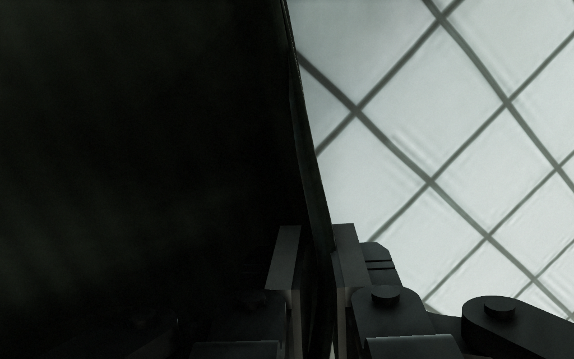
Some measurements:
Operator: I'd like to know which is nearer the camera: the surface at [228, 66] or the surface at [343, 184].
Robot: surface at [228, 66]
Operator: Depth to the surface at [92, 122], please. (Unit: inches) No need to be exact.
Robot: 5
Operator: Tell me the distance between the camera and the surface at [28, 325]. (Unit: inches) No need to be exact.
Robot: 6
